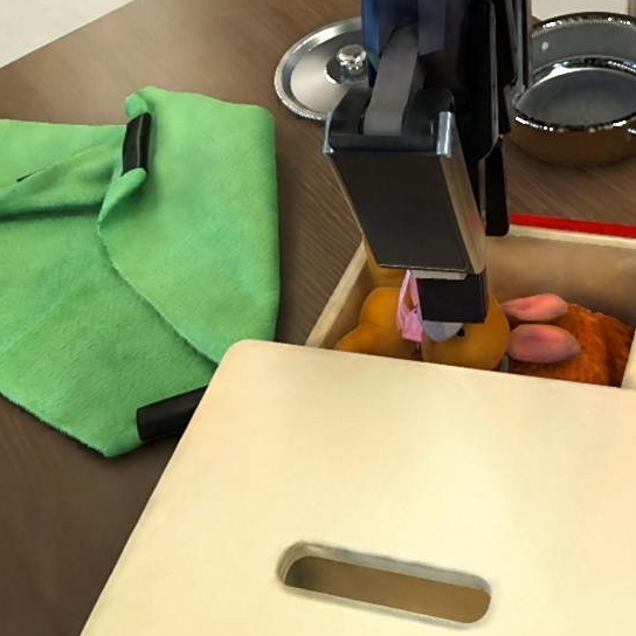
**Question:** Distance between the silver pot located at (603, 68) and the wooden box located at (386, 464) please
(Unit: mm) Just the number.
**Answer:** 347

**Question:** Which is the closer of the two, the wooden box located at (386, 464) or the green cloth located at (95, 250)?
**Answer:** wooden box

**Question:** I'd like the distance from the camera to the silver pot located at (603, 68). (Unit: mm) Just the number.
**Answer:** 550

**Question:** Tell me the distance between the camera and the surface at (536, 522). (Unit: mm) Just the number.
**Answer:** 268

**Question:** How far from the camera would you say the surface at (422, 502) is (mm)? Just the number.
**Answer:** 281

